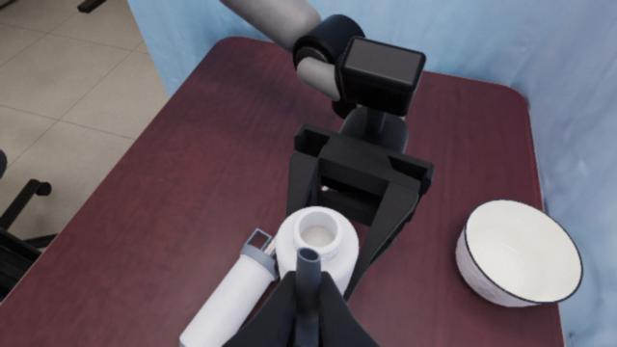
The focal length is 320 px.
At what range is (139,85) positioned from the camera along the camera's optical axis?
5.630 feet

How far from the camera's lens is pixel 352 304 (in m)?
0.368

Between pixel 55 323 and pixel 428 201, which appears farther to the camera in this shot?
pixel 428 201

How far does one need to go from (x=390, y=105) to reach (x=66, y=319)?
0.406 meters

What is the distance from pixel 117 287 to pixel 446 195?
43.7 cm

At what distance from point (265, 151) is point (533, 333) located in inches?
15.82

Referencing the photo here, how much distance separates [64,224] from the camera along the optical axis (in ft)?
4.042

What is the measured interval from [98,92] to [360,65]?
6.277 ft

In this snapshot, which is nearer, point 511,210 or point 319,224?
point 319,224

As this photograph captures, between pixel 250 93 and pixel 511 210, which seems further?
pixel 250 93

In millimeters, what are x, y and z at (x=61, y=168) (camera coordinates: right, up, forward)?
(-1061, 23, 1387)

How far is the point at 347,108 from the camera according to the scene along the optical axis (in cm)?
30.8

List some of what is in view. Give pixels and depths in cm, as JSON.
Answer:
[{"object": "white syringe barrel", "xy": [223, 325], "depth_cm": 31.4}, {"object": "white bowl", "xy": [498, 247], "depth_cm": 40.6}]

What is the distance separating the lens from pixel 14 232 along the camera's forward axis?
120.8 cm

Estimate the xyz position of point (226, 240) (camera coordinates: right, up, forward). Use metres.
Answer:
(-0.105, -0.085, 0.411)

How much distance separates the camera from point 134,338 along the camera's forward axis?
34.3cm

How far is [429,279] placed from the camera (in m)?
0.386

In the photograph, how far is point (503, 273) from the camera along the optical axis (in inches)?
15.21
